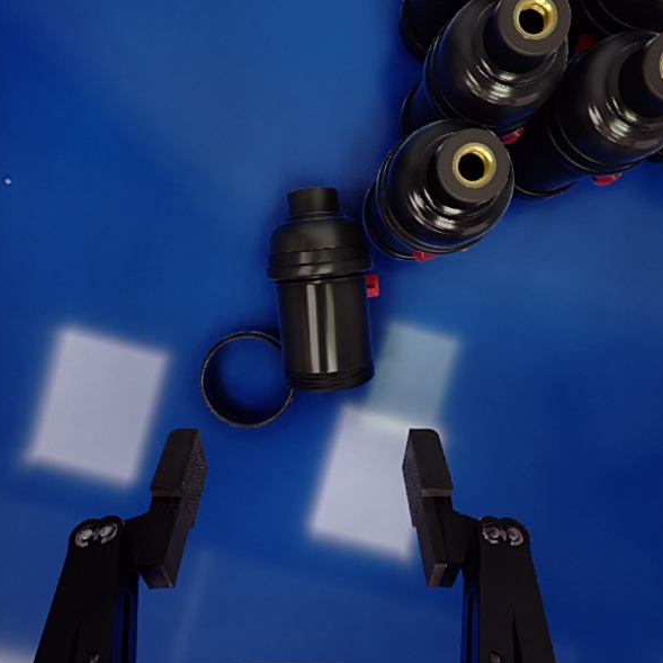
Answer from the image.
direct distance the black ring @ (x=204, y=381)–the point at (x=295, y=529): 0.078 meters
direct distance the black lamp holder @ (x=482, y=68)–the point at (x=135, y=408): 0.180 meters
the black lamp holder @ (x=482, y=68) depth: 0.115 meters
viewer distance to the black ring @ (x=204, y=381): 0.175 meters
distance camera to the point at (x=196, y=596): 0.193 meters
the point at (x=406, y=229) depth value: 0.129 meters
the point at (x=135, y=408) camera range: 0.183 meters
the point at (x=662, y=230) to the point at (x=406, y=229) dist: 0.136 meters
